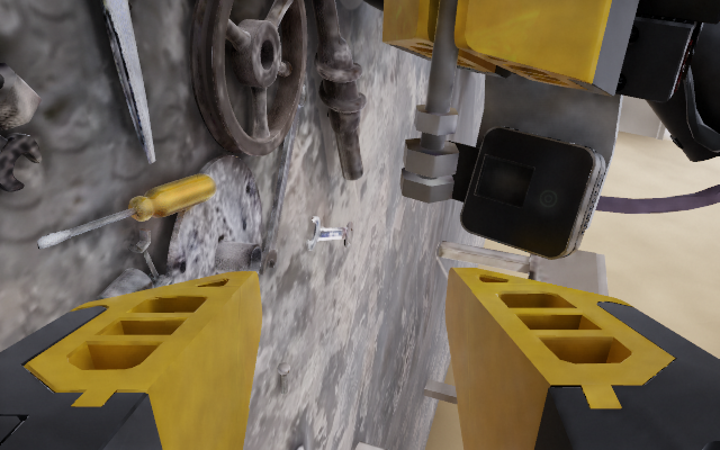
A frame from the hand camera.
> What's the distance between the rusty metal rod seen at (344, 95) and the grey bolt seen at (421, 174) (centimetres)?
Approximately 44.8cm
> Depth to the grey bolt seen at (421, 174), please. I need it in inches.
Approximately 5.9in
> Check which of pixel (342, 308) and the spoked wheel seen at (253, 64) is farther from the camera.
Pixel (342, 308)
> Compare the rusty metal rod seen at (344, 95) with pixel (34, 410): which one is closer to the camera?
Pixel (34, 410)
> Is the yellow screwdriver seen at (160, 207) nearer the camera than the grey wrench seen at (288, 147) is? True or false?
True
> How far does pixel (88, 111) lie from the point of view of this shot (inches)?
Approximately 11.9in
